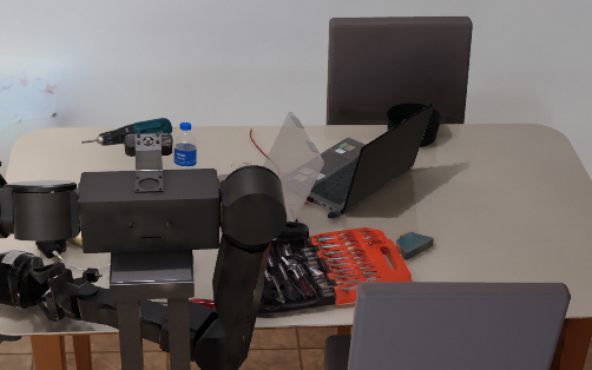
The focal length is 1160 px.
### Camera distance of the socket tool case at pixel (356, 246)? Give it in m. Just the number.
2.85

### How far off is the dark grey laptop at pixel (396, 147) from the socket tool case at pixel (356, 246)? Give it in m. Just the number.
0.33

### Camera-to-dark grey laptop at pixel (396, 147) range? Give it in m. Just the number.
3.03

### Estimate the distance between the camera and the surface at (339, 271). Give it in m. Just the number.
2.76

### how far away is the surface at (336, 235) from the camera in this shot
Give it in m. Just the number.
2.89

